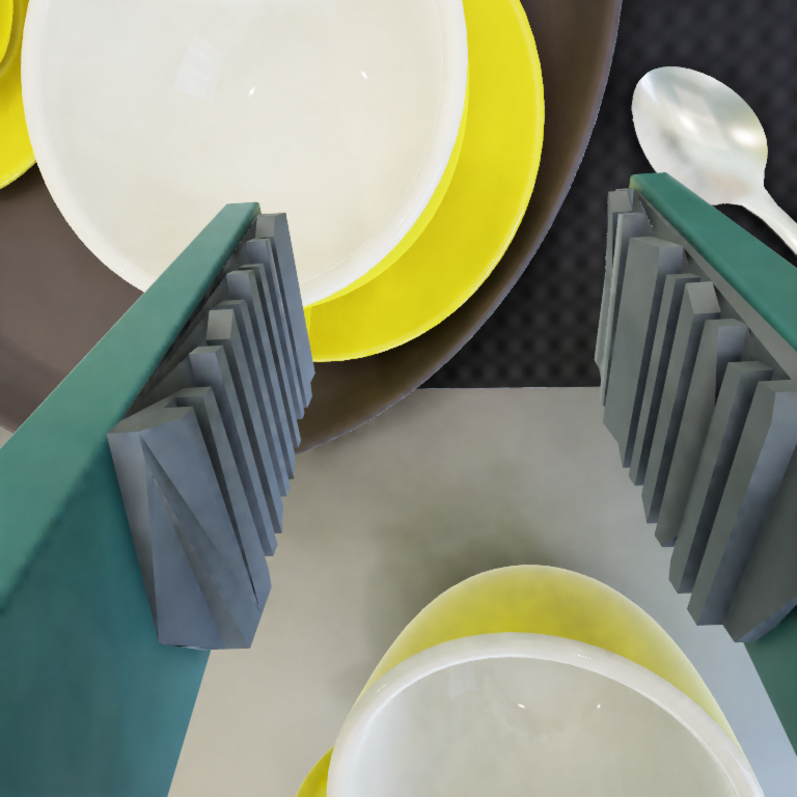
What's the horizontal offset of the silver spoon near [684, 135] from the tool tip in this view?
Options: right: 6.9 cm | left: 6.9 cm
right: 6.9 cm
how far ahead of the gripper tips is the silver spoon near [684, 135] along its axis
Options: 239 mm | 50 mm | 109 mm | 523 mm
109 mm
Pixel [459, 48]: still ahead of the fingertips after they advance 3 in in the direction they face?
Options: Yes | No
No
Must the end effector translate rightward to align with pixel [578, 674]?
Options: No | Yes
Yes
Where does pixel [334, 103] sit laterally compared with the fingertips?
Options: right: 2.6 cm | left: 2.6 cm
left: 2.6 cm
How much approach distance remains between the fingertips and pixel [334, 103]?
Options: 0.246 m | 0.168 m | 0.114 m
0.114 m
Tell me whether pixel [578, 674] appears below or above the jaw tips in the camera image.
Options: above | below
below
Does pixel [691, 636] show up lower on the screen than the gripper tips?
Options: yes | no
yes
